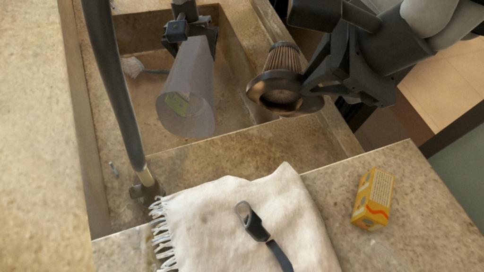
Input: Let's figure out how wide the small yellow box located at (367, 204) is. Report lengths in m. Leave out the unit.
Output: 0.049
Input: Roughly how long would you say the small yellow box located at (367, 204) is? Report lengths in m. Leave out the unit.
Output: 0.088
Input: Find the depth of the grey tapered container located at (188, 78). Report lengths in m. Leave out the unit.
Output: 0.598
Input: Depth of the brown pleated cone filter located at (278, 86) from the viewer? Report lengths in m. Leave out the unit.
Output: 0.364
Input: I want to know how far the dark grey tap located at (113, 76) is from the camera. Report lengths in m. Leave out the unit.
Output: 0.283
